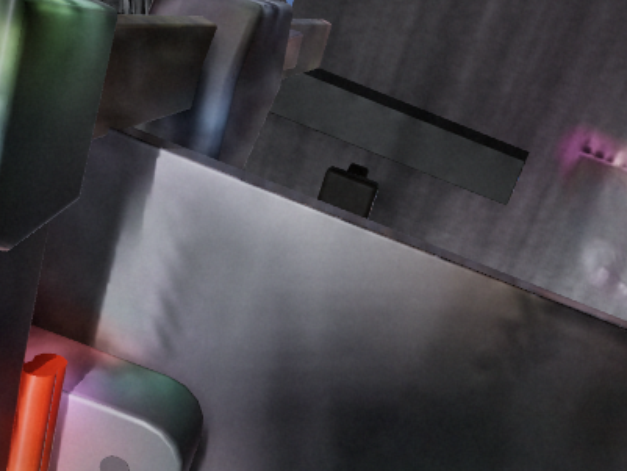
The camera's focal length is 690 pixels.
From the lens, the surface at (103, 208) is about 13.6cm away.
The surface at (376, 287) lies at roughly 13.0cm from the camera.
The estimated distance from the surface at (103, 208) to the surface at (376, 287) is 5.3cm.
